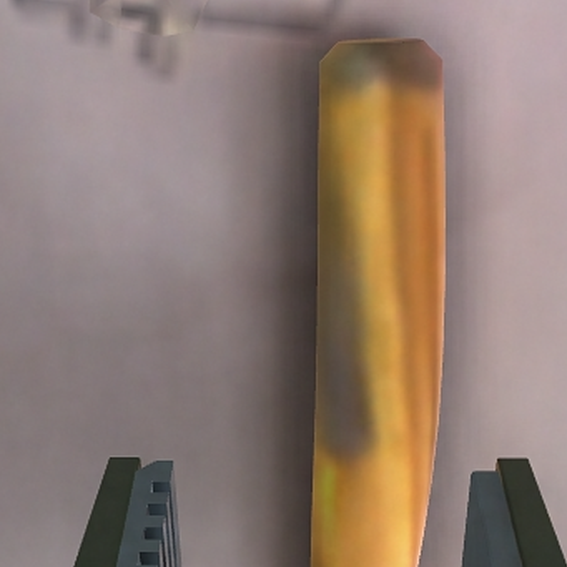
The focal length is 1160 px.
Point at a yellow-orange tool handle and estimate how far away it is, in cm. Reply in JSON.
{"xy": [373, 195], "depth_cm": 14.9}
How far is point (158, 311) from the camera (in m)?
0.18
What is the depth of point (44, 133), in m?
0.17
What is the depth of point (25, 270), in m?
0.18
